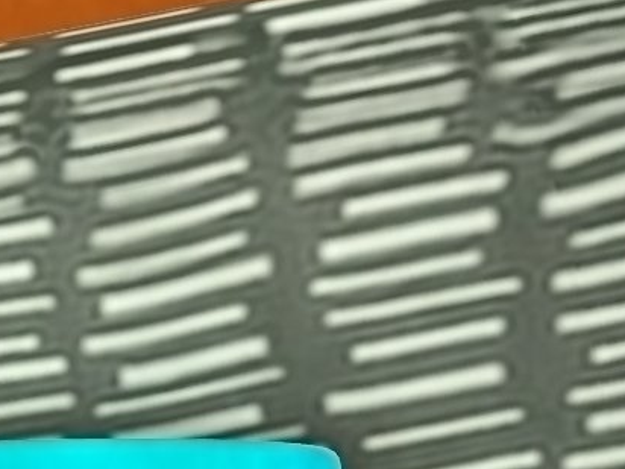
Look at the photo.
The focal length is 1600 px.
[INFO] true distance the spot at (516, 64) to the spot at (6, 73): 78mm.
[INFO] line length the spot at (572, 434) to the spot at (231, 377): 53mm.
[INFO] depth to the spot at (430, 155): 249mm.
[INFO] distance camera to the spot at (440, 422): 247mm.
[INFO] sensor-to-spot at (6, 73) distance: 248mm.
